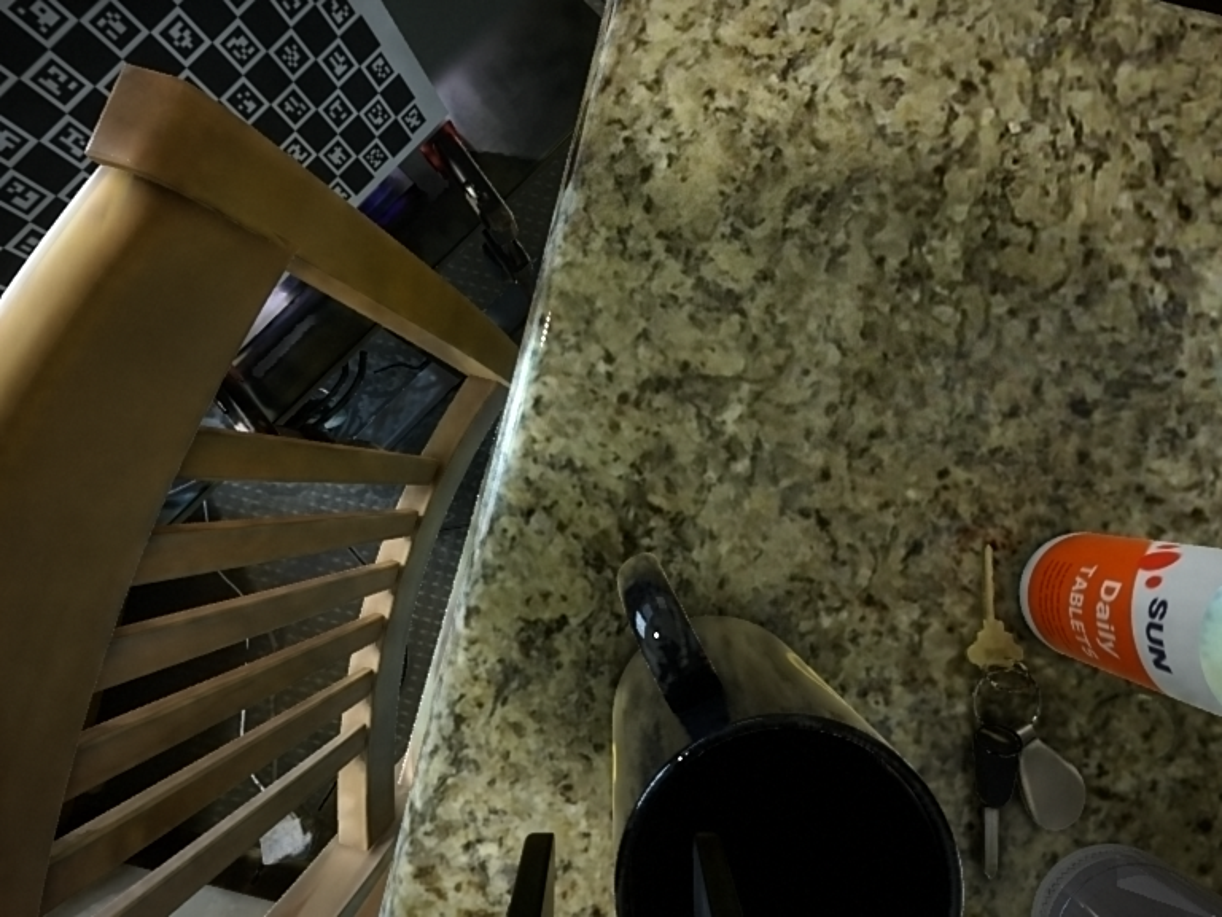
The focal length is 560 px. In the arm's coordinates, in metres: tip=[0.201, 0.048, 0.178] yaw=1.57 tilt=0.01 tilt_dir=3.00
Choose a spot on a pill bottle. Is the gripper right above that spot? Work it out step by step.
Pill bottle: pixel (1165, 604)
Going straight down, the gripper lands at: (616, 713)
Gap right in the picture ≈ 0.166 m
Gap up in the picture ≈ 0.059 m
Picture right, in the arm's axes = (cos(yaw), sin(yaw)) = (cos(1.57), sin(1.57)) = (0.001, 1.000)
Picture up, in the arm's axes = (-sin(yaw), cos(yaw)) = (-1.000, 0.001)
Move = gap right × picture right + gap up × picture up = 0.166 × (0.001, 1.000) + 0.059 × (-1.000, 0.001) = (-0.059, 0.166) m
New position = tip + move = (0.201, 0.048) + (-0.059, 0.166) = (0.142, 0.214) m
Length of the move = √((-0.059)² + 0.166²) = 0.176 m
Lined up (within 0.02 m)? 0.176 ≥ 0.02, so no
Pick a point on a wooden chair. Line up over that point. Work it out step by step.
Wooden chair: pixel (107, 347)
Going straight down, the gripper lands at: (616, 713)
Gap right in the picture ≈ -0.166 m
Gap up in the picture ≈ 0.139 m
Picture right, in the arm's axes = (cos(yaw), sin(yaw)) = (cos(1.57), sin(1.57)) = (0.001, 1.000)
Picture up, in the arm's axes = (-sin(yaw), cos(yaw)) = (-1.000, 0.001)
Move = gap right × picture right + gap up × picture up = -0.166 × (0.001, 1.000) + 0.139 × (-1.000, 0.001) = (-0.139, -0.166) m
New position = tip + move = (0.201, 0.048) + (-0.139, -0.166) = (0.062, -0.118) m
Length of the move = √((-0.139)² + (-0.166)²) = 0.217 m
Already lined up (within 0.02 m)? 0.217 ≥ 0.02, so no
